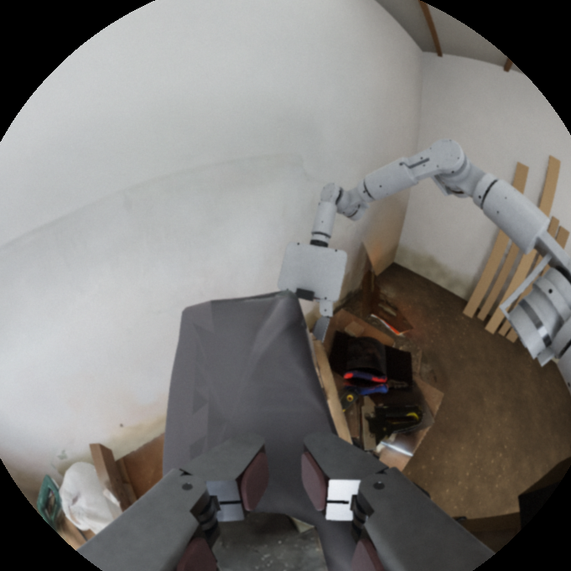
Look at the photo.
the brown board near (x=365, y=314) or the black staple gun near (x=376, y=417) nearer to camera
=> The black staple gun.
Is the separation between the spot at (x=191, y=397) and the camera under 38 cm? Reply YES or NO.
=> YES.
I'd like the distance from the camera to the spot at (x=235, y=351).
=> 24.0 cm.
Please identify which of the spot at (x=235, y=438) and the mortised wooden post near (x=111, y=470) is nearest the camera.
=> The spot at (x=235, y=438).
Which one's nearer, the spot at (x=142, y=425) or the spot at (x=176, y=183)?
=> The spot at (x=176, y=183).
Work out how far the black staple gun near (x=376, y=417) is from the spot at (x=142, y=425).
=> 132.5 cm.
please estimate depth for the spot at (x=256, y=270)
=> 114.2 cm.
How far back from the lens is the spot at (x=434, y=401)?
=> 43.6 cm.
